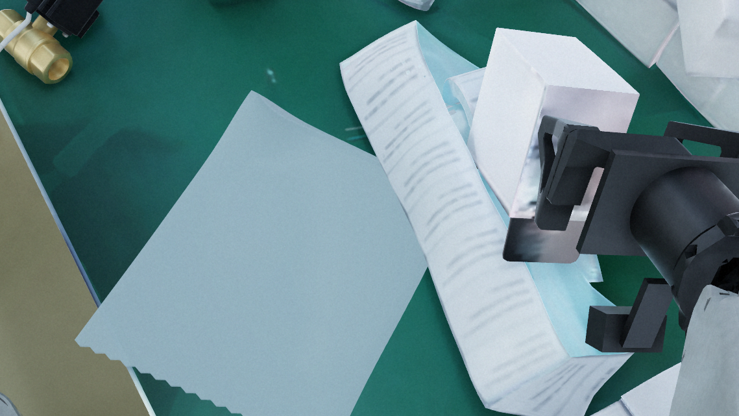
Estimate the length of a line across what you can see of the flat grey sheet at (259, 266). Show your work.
Actual size ≈ 20.1 cm
Endpoints: (164, 217), (391, 334)
Apparent size = √((391 - 164)² + (334 - 217)²) = 255 px
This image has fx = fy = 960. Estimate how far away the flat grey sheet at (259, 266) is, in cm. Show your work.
Depth = focal length × actual size / apparent size = 960 × 20.1 / 255 = 75.7 cm
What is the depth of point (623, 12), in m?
0.866
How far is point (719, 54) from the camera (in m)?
0.755
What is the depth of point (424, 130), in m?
0.755
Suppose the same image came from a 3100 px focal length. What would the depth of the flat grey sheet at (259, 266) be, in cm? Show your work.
Depth = focal length × actual size / apparent size = 3100 × 20.1 / 255 = 244.4 cm
